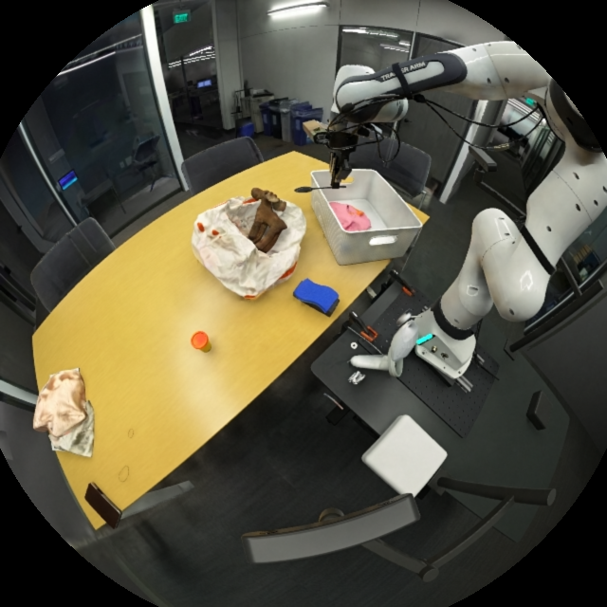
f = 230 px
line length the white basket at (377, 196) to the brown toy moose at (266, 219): 509 mm.
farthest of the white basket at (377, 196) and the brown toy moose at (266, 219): The white basket.
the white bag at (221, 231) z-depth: 565 mm.
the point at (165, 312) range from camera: 647 mm.
